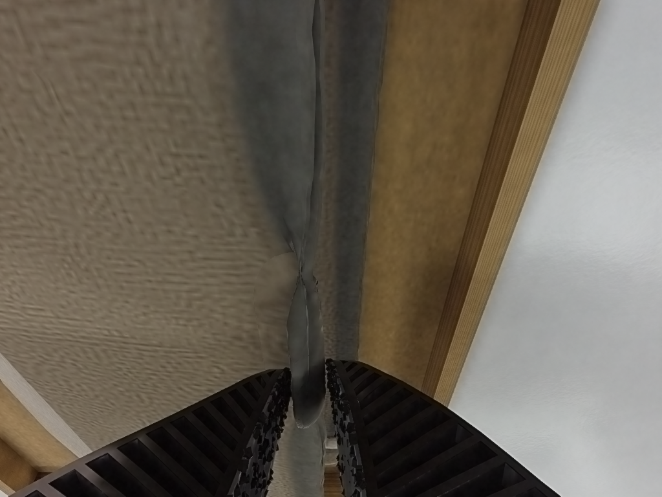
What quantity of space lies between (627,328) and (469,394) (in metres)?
0.085

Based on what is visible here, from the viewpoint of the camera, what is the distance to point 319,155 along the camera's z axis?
0.211ft

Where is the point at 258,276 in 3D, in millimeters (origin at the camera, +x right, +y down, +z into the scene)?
(-14, 5, 81)

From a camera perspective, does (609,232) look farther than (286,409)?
Yes

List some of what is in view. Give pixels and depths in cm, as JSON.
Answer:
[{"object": "wooden tray wall", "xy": [533, 87], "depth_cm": 10.1}]

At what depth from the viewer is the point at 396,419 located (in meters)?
0.068

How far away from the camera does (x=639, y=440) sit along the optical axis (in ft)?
0.918

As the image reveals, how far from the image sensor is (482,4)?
105 millimetres

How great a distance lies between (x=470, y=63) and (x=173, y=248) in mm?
89

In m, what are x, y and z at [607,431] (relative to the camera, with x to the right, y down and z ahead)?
(0.173, 0.115, 0.272)

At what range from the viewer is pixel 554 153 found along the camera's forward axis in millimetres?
141

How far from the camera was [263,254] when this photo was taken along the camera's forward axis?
0.077 metres

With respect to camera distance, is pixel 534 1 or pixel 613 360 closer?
pixel 534 1

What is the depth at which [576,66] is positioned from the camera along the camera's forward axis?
0.401ft

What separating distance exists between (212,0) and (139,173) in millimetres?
29

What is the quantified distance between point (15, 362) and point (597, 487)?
394 mm

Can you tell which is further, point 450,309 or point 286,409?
point 450,309

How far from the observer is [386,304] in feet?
0.586
